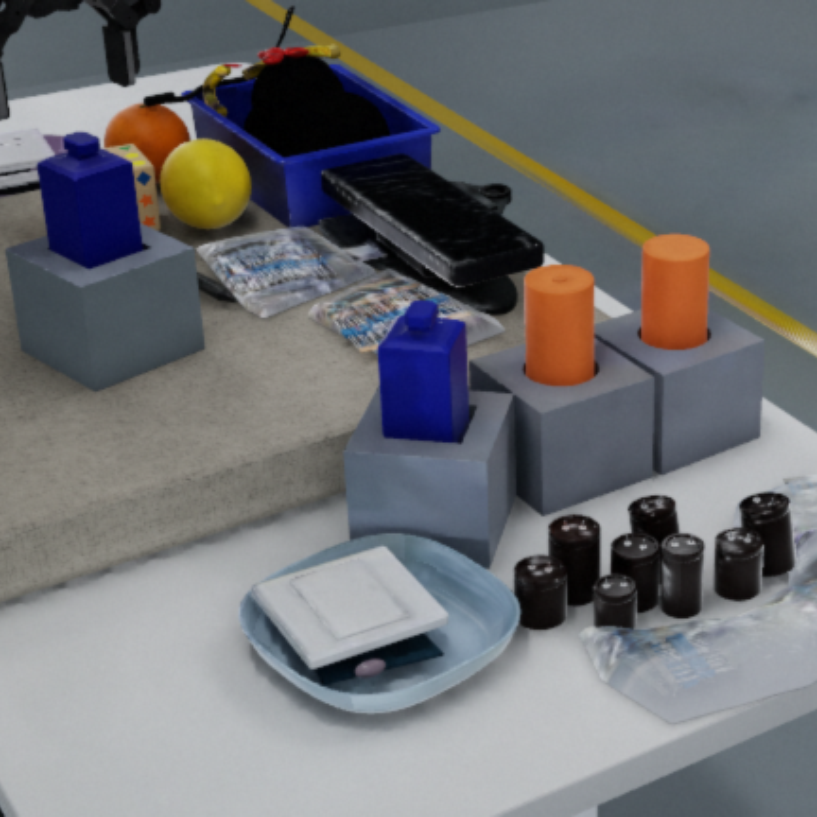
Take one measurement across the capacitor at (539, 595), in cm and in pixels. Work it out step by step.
Actual span ≈ 4.5 cm
Opposite edges: (539, 554), (539, 629)
Span in pixels = 629 - 554 = 75 px
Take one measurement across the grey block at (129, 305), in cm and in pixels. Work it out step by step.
Actual span ≈ 12.3 cm
Opposite edges: (17, 321), (198, 296)
Span in pixels = sqrt((198 - 17)^2 + (321 - 296)^2) = 183 px
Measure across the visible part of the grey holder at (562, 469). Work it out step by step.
Actual span ≈ 9.7 cm
Opposite edges: (514, 435), (654, 385)
Span in pixels = sqrt((654 - 514)^2 + (435 - 385)^2) = 149 px
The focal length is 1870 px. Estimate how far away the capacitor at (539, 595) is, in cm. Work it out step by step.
Distance = focal length * actual span / span in pixels = 1870 * 4.5 / 75 = 112.2 cm
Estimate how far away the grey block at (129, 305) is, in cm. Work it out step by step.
Distance = focal length * actual span / span in pixels = 1870 * 12.3 / 183 = 125.7 cm
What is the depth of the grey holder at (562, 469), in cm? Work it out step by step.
Distance = focal length * actual span / span in pixels = 1870 * 9.7 / 149 = 121.7 cm
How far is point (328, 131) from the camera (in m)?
1.49
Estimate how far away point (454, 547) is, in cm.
116.0
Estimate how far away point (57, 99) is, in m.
1.89
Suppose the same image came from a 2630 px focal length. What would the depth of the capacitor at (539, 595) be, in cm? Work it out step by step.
Distance = focal length * actual span / span in pixels = 2630 * 4.5 / 75 = 157.8 cm
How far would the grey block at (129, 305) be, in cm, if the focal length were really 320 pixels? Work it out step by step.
Distance = focal length * actual span / span in pixels = 320 * 12.3 / 183 = 21.5 cm
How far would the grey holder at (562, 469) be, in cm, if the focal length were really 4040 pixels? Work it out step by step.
Distance = focal length * actual span / span in pixels = 4040 * 9.7 / 149 = 263.0 cm
